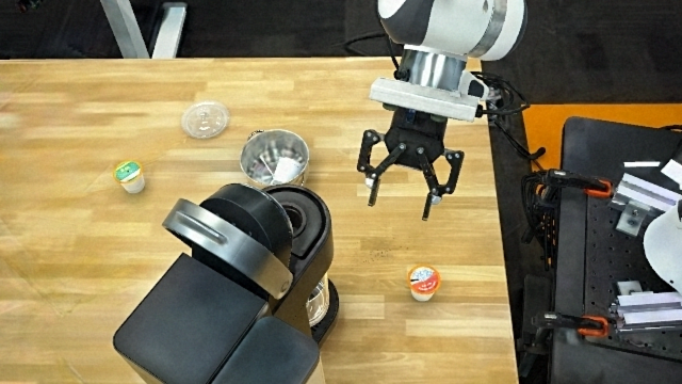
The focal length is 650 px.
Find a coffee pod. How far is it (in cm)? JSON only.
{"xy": [425, 286], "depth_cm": 99.3}
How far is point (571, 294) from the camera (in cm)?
101.3
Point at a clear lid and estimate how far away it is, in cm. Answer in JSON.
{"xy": [213, 123], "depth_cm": 122.9}
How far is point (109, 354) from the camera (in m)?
0.998
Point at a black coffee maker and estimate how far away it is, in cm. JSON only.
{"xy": [287, 255], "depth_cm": 70.8}
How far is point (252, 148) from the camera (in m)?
1.166
